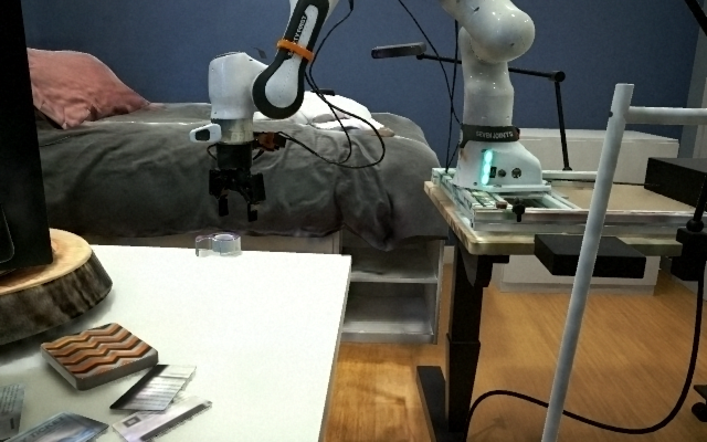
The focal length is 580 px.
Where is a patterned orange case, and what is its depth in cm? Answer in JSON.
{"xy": [88, 368], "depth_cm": 55.0}
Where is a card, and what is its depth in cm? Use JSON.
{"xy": [158, 395], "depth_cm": 52.6}
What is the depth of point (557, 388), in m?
0.73
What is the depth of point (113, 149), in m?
2.19
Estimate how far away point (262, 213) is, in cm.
212.8
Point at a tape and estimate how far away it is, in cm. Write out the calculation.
Position in the image: (215, 242)
Edge pixels: (195, 244), (240, 244)
Apparent size = 240 - 195 = 45 px
True size: about 7.2 cm
Depth = focal length * true size / apparent size = 580 * 7.2 / 45 = 92.8 cm
